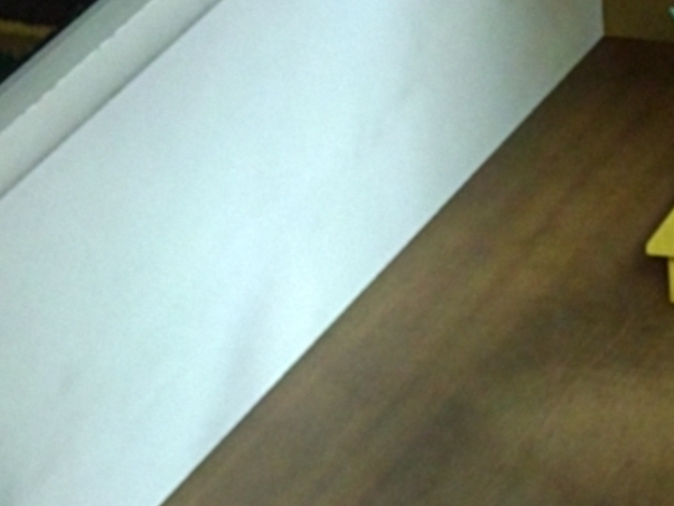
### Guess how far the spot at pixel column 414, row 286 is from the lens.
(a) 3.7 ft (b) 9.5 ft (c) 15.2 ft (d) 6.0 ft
(c) 15.2 ft

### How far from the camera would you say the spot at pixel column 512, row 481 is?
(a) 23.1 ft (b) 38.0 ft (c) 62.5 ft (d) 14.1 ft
(d) 14.1 ft

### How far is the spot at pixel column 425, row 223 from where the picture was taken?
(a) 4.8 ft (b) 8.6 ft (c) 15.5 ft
(c) 15.5 ft

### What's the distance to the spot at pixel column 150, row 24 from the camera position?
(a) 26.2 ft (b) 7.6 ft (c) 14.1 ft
(c) 14.1 ft

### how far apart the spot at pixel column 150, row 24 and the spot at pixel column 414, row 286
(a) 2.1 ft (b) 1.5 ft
(b) 1.5 ft

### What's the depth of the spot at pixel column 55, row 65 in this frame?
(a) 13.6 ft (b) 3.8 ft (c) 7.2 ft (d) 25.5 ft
(a) 13.6 ft

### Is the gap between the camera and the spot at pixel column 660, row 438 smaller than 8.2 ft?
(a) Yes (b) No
(b) No

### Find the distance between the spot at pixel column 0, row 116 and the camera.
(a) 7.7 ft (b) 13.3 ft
(b) 13.3 ft

